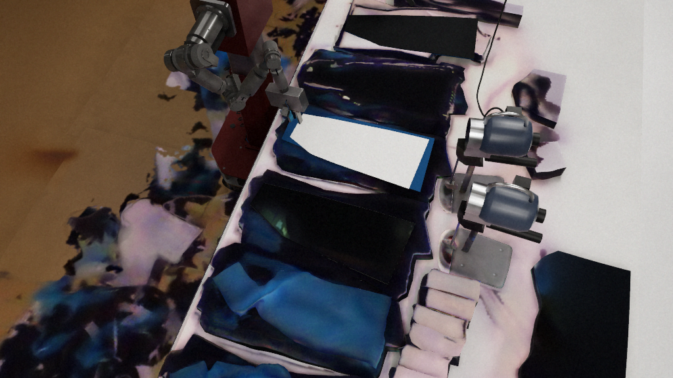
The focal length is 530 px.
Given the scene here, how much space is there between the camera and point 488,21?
2.463m

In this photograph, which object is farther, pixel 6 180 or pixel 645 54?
pixel 6 180

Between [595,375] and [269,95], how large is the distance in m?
1.432

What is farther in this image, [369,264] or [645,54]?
[645,54]

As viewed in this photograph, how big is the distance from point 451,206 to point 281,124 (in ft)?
2.494

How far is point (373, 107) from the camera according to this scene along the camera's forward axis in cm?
220.1

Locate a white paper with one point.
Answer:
(321, 133)

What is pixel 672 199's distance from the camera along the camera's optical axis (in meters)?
1.987

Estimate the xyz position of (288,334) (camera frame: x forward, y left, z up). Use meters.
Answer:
(1.726, 0.156, -0.470)

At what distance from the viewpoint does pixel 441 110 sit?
2.202 meters

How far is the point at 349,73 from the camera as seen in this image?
2.296 metres

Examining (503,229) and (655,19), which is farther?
(655,19)

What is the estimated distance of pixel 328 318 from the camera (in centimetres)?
174.6

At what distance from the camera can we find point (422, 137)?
2.107 meters

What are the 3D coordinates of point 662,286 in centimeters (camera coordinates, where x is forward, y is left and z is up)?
(181.8, -110.9, -33.2)

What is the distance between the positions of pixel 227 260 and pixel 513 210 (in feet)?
3.186

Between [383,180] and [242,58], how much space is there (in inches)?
29.72

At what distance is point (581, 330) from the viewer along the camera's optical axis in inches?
67.22
